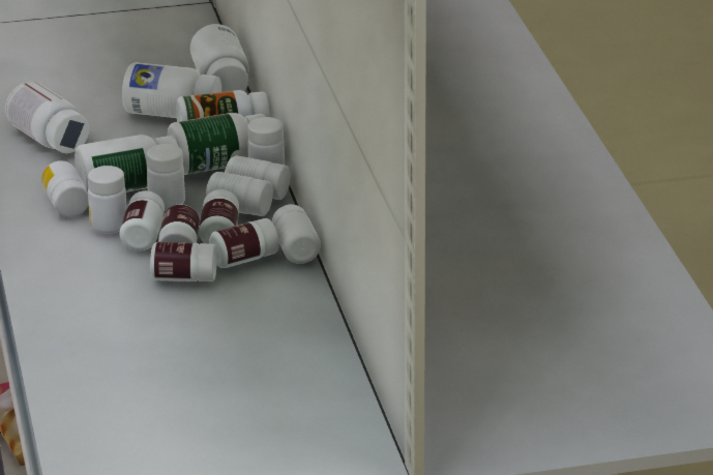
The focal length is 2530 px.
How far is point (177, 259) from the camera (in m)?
2.158
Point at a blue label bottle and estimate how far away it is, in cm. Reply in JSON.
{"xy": [164, 94], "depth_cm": 242.5}
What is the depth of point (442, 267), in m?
2.214
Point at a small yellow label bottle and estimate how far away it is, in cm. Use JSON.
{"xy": [56, 172], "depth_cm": 228.7}
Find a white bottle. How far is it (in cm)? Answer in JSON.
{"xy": [30, 114], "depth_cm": 238.2}
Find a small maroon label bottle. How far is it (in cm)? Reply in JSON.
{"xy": [143, 212], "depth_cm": 221.9}
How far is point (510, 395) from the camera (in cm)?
203.2
